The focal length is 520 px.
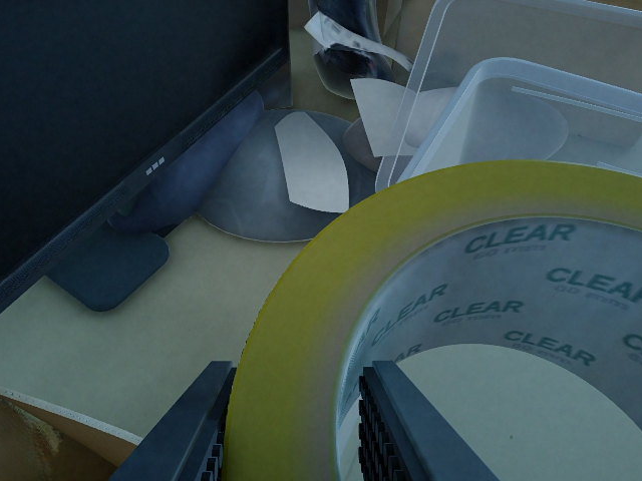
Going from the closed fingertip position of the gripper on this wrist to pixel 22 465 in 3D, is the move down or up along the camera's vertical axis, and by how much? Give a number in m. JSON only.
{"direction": "down", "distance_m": 0.082}

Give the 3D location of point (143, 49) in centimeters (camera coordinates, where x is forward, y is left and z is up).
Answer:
(38.6, 13.4, 14.5)

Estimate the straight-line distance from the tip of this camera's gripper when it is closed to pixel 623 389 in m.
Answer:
0.083

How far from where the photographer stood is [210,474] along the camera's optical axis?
0.205ft

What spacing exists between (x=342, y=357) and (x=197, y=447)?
2.6 centimetres

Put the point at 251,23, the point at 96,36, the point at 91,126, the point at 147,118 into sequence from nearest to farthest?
the point at 96,36, the point at 91,126, the point at 147,118, the point at 251,23

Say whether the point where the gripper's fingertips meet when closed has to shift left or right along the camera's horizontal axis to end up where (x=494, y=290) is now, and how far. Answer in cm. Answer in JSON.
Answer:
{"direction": "right", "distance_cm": 4.4}

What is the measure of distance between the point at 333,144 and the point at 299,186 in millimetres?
69

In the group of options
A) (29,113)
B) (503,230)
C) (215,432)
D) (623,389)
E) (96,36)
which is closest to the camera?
(215,432)

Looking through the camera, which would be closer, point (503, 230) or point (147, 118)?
point (503, 230)

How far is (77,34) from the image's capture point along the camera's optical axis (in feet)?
1.081

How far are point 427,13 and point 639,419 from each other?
0.543m

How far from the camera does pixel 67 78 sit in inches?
13.25

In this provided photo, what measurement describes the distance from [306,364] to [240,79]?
47.5 cm

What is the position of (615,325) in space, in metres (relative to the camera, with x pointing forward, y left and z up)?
(0.120, -0.067, -0.019)

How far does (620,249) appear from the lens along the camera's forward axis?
10.4 cm

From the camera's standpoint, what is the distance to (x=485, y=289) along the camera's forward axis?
12.0 cm

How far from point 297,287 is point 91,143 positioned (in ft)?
1.127

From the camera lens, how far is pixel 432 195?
0.103 meters

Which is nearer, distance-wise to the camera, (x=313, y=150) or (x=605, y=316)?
(x=605, y=316)

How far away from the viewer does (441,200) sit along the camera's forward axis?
10.3cm

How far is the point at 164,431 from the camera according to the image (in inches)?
2.73

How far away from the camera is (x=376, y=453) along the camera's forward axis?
0.080 m

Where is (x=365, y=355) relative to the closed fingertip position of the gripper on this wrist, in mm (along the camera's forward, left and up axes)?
(5, -13, 12)

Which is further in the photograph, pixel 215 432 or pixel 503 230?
pixel 503 230

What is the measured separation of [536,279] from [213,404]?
0.250ft

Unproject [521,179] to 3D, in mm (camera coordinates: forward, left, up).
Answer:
(107, -41, 12)
